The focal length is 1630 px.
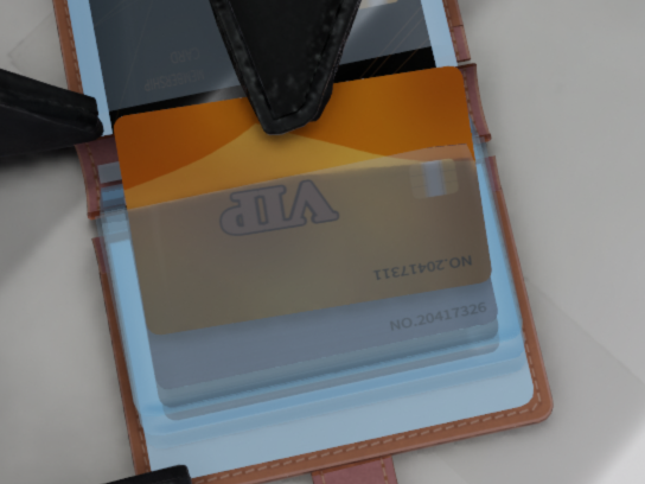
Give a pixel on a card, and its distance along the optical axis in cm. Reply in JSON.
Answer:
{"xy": [383, 107], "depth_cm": 39.8}

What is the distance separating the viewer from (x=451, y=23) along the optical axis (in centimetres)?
43.2

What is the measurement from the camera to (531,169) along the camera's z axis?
16.74 inches

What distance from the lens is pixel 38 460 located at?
41.3 centimetres

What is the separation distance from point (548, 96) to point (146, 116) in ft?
0.35

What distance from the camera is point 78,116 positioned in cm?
40.7

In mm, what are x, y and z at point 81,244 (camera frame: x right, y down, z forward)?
(-62, 1, 425)

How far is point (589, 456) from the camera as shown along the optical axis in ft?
1.34

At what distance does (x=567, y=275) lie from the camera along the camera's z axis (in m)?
0.42

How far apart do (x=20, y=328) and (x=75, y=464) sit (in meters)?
0.04

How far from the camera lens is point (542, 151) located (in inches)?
16.77

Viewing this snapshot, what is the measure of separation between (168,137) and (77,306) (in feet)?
0.18

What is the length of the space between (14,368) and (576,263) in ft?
0.48

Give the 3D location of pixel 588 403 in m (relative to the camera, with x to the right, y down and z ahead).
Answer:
(0.067, 0.041, 0.411)

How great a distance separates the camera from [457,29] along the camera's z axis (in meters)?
0.43
